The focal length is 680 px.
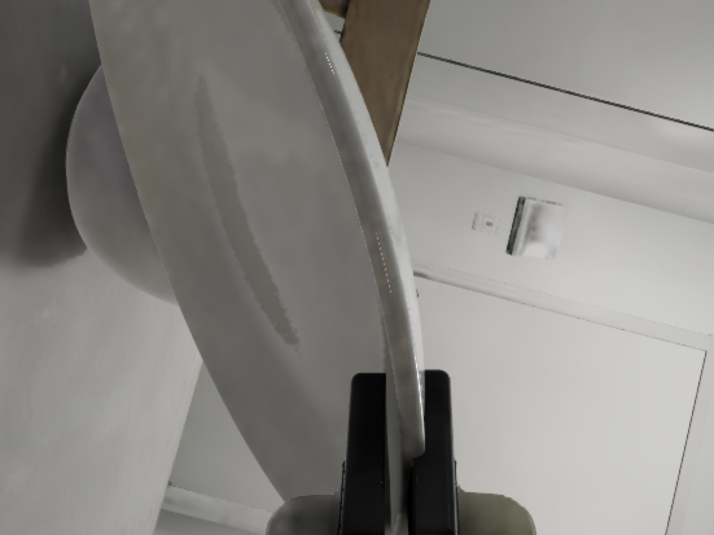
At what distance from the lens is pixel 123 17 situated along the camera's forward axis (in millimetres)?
226

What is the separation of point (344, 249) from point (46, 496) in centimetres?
34.8

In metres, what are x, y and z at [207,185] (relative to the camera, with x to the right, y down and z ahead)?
(-0.052, -0.029, 0.245)

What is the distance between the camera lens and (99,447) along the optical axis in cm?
48.0

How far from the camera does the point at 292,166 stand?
6.54 inches

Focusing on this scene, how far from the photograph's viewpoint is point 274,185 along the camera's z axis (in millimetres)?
184

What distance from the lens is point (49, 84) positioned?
0.310 meters

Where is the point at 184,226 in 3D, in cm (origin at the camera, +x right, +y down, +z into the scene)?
(-6.5, -1.6, 26.4)

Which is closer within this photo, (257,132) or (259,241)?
(257,132)

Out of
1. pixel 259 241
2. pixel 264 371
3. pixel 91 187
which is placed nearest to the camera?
pixel 259 241

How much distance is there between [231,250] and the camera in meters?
0.247

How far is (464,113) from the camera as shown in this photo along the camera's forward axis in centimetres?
199.7

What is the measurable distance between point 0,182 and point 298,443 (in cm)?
17.4

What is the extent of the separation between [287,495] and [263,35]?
0.142 m

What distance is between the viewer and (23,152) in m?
0.304

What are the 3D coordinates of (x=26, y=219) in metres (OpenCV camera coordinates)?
(-0.149, -0.022, 0.319)

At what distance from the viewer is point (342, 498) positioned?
111 millimetres

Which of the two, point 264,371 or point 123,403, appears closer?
point 264,371

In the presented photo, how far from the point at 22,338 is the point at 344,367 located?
227 mm

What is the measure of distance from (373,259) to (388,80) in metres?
0.762

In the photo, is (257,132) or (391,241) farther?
(257,132)

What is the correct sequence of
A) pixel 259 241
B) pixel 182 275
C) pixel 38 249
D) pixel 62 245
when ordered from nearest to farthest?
1. pixel 259 241
2. pixel 182 275
3. pixel 38 249
4. pixel 62 245
